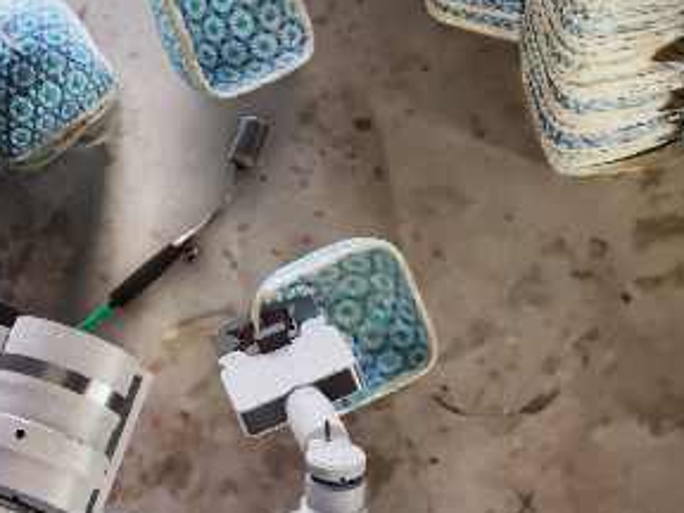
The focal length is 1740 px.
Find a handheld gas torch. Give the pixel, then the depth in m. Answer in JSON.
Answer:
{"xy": [250, 157], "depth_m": 2.467}

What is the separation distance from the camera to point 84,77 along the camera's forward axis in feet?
7.917

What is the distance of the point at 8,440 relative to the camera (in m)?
1.314

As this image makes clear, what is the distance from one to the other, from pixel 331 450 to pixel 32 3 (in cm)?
86.4

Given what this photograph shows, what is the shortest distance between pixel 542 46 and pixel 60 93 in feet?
2.175

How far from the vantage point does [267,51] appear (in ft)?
8.371

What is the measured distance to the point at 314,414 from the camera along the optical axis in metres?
1.966

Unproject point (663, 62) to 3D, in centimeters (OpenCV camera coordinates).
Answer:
(41.3, -24.8, 223.3)

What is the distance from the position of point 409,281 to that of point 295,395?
0.306m

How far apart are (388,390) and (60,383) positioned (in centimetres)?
103.1

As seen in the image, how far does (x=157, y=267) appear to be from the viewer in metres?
2.428

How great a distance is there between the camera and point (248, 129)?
247.2cm

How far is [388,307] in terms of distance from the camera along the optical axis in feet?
7.815

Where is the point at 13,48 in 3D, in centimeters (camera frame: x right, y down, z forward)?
(-44.8, -28.3, 237.3)

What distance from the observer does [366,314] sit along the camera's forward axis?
239.7 cm
